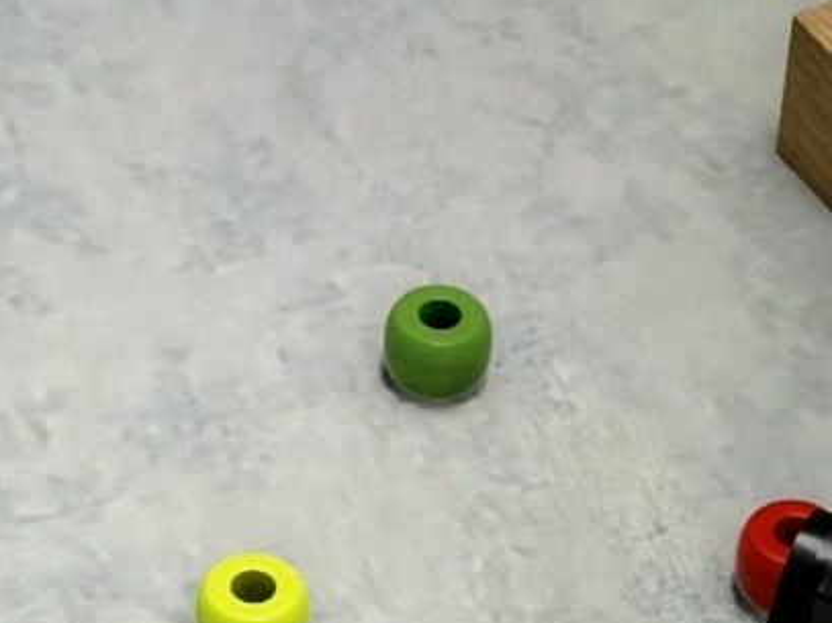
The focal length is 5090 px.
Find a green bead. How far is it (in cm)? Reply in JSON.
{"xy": [426, 346], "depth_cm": 131.9}
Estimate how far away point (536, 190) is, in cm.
139.4
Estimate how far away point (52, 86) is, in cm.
142.3
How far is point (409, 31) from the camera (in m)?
1.443
